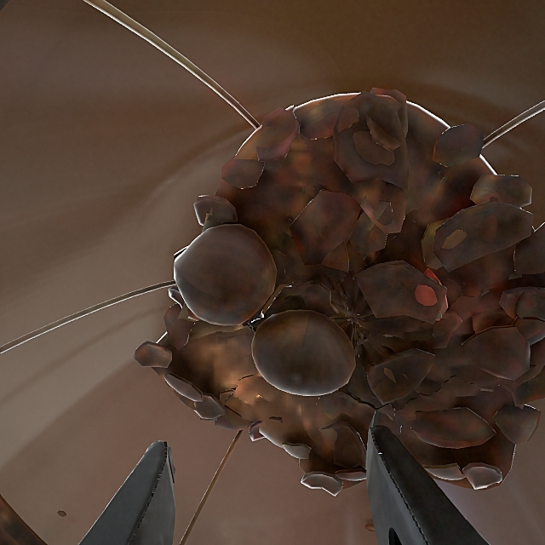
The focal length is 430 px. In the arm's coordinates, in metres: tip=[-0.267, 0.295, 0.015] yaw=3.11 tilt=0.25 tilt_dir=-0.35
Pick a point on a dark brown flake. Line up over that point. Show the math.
Dark brown flake: pixel (376, 286)
Spot straight below the gripper: (287, 388)
Gap right in the picture ≈ 0.022 m
Gap up in the picture ≈ 0.024 m
Picture right, in the arm's axes = (cos(yaw), sin(yaw)) = (cos(3.11), sin(3.11)) = (-1.000, 0.032)
Picture up, in the arm's axes = (-sin(yaw), cos(yaw)) = (-0.032, -1.000)
Move = gap right × picture right + gap up × picture up = 0.022 × (-1.000, 0.032) + 0.024 × (-0.032, -1.000) = (-0.023, -0.023) m
Target = tip + move = (-0.267, 0.295) + (-0.023, -0.023) = (-0.290, 0.272) m
Length of the move = √((-0.023)² + (-0.023)²) = 0.033 m
Already lined up (within 0.02 m)? 0.033 ≥ 0.02, so no
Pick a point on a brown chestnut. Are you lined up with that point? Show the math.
Brown chestnut: pixel (298, 362)
Spot straight below the gripper: (287, 388)
Gap right in the picture ≈ 0.004 m
Gap up in the picture ≈ 0.009 m
Picture right, in the arm's axes = (cos(yaw), sin(yaw)) = (cos(3.11), sin(3.11)) = (-1.000, 0.032)
Picture up, in the arm's axes = (-sin(yaw), cos(yaw)) = (-0.032, -1.000)
Move = gap right × picture right + gap up × picture up = 0.004 × (-1.000, 0.032) + 0.009 × (-0.032, -1.000) = (-0.004, -0.009) m
Target = tip + move = (-0.267, 0.295) + (-0.004, -0.009) = (-0.271, 0.286) m
Length of the move = √((-0.004)² + (-0.009)²) = 0.010 m
Lined up (within 0.02 m)? 0.010 < 0.02, so yes
